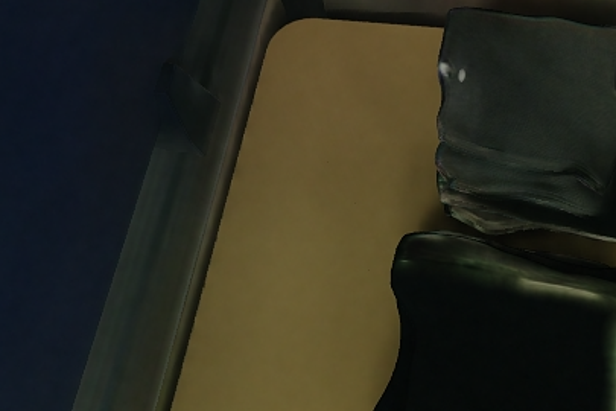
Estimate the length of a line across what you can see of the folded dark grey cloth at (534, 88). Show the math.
Physical size ≈ 15.4 cm
Endpoints: (521, 199), (543, 15)
Size in the image = √((543 - 521)² + (199 - 15)²) = 185 px
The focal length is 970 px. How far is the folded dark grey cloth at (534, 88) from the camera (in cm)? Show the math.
Distance from the camera = focal length × physical size / size in the image = 970 × 15.4 / 185 = 80.7 cm
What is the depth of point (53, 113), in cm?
60.1
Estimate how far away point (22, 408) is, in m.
0.601
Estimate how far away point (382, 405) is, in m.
0.702
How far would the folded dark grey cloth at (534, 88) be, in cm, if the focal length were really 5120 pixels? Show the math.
Distance from the camera = focal length × physical size / size in the image = 5120 × 15.4 / 185 = 426.2 cm
